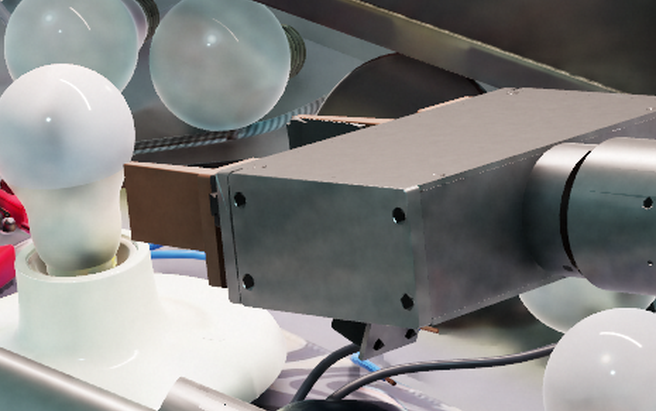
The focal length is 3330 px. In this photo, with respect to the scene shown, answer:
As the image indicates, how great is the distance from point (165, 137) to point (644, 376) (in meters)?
0.35

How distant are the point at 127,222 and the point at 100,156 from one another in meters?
0.18

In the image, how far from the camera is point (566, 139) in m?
1.05

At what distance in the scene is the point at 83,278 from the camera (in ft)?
3.95

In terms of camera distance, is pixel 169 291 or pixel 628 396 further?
pixel 169 291

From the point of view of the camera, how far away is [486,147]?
1.05m

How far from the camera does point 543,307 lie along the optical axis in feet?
4.12

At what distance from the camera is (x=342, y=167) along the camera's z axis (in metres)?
1.04

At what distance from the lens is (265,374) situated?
3.986 ft

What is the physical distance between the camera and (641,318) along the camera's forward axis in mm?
1169

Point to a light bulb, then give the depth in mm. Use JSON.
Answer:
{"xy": [216, 68], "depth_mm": 1407}

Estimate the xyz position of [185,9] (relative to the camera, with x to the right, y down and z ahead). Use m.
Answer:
(-0.061, -0.084, 1.421)

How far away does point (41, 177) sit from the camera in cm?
119.0

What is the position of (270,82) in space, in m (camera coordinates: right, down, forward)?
(-0.025, -0.052, 1.419)

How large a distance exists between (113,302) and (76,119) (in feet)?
0.23

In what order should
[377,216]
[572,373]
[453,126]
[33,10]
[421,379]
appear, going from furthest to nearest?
[33,10], [421,379], [572,373], [453,126], [377,216]

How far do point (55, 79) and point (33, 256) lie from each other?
75 mm

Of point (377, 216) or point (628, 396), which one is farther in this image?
point (628, 396)

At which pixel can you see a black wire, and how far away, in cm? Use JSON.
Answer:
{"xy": [542, 353], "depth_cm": 120.8}
